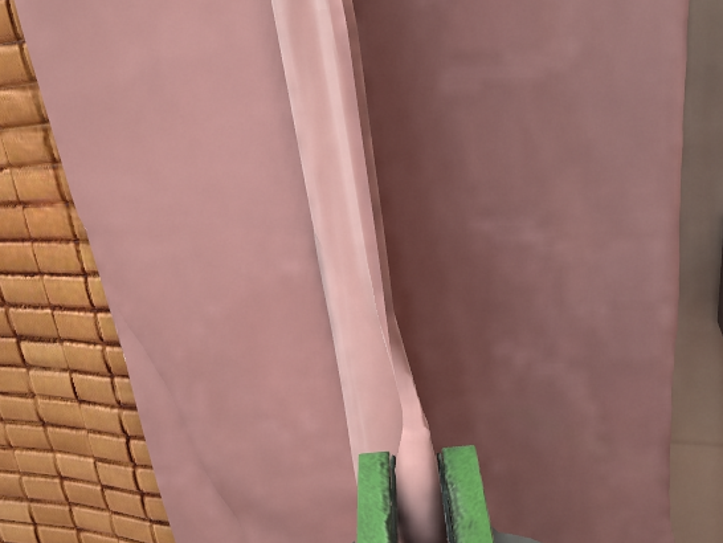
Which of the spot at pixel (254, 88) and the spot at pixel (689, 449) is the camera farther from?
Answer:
the spot at pixel (689, 449)
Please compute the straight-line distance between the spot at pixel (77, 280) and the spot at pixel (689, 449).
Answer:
approx. 81.4 cm
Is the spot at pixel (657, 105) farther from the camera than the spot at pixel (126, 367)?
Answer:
no
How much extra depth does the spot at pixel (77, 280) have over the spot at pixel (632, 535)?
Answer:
approx. 5.5 cm
